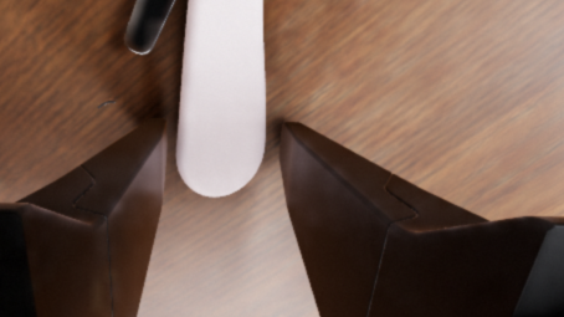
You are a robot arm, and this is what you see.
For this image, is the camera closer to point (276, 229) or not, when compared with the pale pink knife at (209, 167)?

nope

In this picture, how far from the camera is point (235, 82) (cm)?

around 10 centimeters

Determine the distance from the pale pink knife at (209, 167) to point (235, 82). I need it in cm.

around 2 centimeters

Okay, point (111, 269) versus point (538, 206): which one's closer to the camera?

point (111, 269)

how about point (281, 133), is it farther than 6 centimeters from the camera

yep

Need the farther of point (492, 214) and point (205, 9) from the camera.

point (492, 214)

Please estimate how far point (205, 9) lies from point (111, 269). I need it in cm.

around 5 centimeters

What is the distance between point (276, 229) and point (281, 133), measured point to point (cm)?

around 3 centimeters

